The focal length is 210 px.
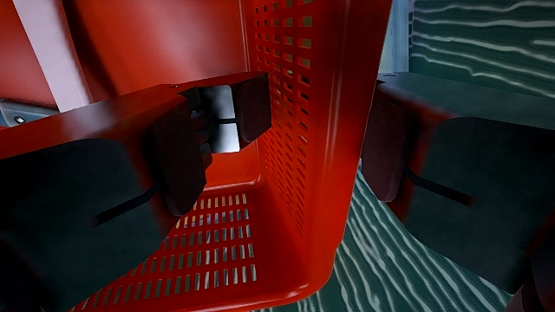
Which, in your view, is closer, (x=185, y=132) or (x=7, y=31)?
(x=185, y=132)

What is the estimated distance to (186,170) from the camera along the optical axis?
0.07 m

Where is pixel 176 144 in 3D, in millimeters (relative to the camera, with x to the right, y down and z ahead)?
(-29, -3, 61)

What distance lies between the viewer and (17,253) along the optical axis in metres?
0.04

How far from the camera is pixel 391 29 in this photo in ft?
0.78

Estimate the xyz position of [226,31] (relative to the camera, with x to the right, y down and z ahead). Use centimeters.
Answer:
(-3.5, -8.5, 14.7)

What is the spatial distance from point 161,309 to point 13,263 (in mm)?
148

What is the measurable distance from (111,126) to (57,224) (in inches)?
0.85

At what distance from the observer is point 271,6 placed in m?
0.11

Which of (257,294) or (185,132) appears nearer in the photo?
(185,132)

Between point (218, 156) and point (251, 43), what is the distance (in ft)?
0.33

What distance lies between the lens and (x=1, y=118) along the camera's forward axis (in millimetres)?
152

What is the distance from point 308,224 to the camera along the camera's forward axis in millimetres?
126

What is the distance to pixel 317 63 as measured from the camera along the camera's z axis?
0.08 m

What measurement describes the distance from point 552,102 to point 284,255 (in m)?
0.17

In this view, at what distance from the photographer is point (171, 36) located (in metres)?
0.14

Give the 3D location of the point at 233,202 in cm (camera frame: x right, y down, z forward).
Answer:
(-4.3, 4.6, 21.1)

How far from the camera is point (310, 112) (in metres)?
0.09

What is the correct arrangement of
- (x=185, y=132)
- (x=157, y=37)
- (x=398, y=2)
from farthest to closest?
(x=398, y=2)
(x=157, y=37)
(x=185, y=132)

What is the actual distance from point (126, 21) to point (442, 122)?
0.18 metres

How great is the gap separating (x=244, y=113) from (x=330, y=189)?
0.182ft

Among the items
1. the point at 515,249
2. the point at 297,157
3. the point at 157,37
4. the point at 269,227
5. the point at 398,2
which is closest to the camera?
the point at 515,249

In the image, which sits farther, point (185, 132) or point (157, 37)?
point (157, 37)
